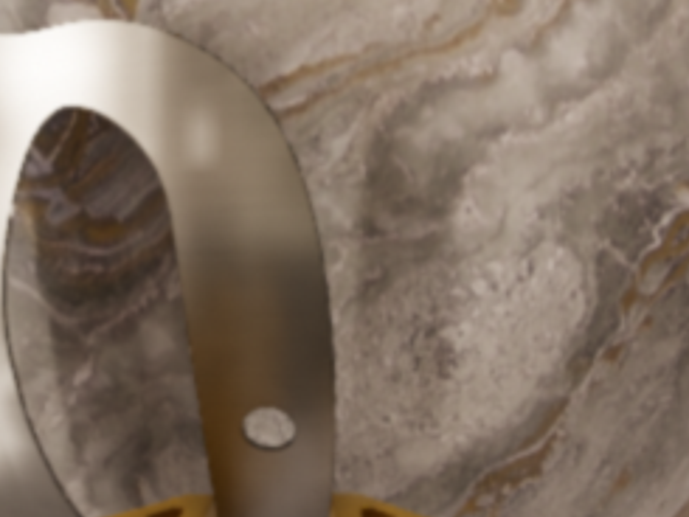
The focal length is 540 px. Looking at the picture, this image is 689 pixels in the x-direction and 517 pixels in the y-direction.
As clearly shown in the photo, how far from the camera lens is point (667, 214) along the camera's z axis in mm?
123

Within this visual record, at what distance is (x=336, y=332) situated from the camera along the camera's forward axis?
0.397ft

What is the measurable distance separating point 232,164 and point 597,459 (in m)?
0.14

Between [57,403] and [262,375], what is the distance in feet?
0.25

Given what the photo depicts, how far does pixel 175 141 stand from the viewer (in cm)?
6.3

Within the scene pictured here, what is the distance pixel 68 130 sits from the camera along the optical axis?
0.10m

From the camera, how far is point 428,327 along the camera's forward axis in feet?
0.41

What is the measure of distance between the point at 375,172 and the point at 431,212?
15 mm

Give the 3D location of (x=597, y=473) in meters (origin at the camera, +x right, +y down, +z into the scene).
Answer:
(0.080, 0.061, 0.143)

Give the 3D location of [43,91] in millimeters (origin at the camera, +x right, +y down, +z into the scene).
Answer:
(-37, -23, 59)

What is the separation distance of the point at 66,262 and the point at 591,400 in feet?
0.46

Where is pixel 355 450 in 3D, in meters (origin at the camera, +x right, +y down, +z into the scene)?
(0.004, 0.048, 0.131)

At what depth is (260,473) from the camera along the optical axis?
0.263 ft

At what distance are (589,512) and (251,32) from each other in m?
0.16

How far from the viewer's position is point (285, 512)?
8.3 centimetres

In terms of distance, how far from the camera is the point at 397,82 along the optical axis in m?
0.11

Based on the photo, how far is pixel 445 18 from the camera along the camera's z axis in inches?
4.16

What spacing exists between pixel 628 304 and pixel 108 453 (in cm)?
14.2
